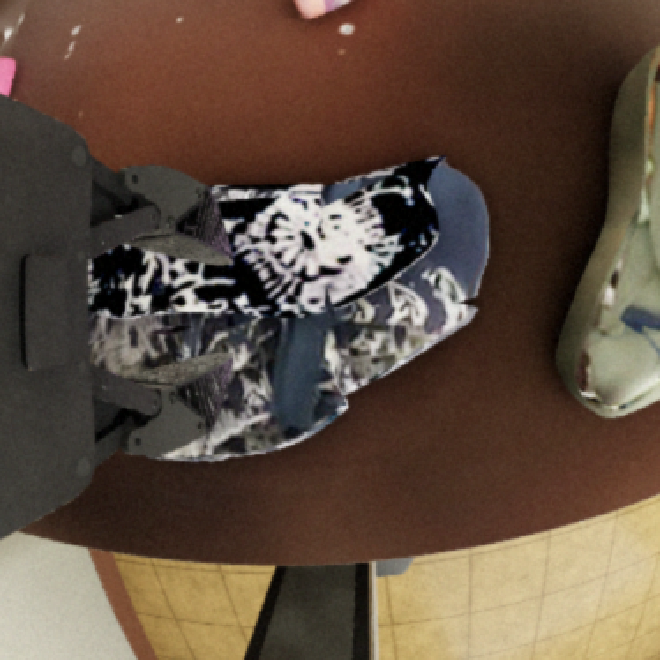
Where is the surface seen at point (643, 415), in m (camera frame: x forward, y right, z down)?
(0.229, 0.239, 0.067)

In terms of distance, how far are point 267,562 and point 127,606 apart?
154.8cm

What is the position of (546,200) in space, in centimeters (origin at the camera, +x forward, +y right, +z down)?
(23.0, 14.6, -8.9)

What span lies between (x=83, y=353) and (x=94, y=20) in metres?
0.404

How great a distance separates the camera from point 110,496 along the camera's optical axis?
27.0cm

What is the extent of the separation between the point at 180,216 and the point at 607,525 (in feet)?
5.145

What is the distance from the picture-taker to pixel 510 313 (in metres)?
0.236

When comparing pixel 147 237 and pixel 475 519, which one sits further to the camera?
pixel 475 519

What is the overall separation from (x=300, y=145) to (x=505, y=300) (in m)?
0.170

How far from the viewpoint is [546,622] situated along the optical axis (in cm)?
107.2

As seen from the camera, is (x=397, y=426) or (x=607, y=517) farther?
(x=607, y=517)

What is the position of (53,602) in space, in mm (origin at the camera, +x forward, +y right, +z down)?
(833, -915, 869)

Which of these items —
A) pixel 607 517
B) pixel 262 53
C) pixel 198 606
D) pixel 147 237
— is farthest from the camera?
pixel 198 606

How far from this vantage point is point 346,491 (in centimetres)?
25.2

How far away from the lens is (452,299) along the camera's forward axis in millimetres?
218

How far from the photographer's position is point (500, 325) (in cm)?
23.7

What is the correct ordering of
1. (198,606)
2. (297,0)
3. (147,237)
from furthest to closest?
(198,606) → (297,0) → (147,237)

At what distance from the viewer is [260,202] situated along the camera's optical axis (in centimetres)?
22.3

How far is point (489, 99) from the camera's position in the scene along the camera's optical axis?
0.229 m

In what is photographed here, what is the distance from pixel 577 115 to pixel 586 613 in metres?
1.777

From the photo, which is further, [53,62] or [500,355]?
[53,62]

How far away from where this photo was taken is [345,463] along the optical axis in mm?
251

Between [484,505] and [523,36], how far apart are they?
0.363 m
